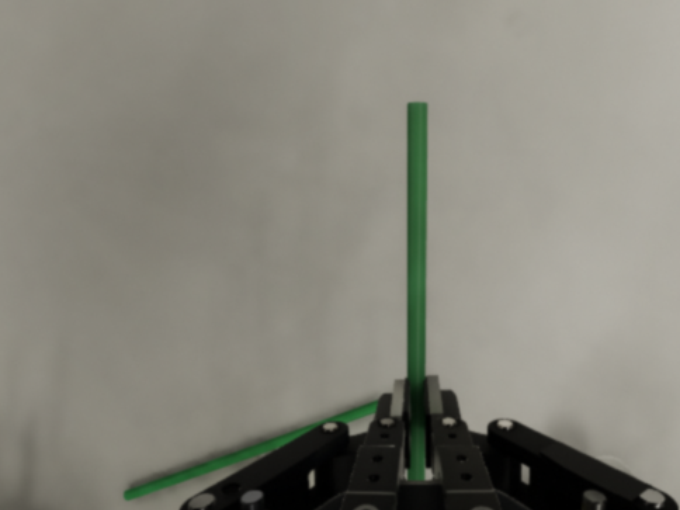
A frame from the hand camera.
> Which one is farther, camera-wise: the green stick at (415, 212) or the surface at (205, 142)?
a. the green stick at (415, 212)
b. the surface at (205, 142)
b. the surface at (205, 142)
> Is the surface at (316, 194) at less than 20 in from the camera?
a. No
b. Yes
b. Yes
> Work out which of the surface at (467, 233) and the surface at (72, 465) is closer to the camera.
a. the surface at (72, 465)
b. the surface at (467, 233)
b. the surface at (467, 233)
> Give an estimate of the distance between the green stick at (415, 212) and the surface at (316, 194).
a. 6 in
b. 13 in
a. 6 in
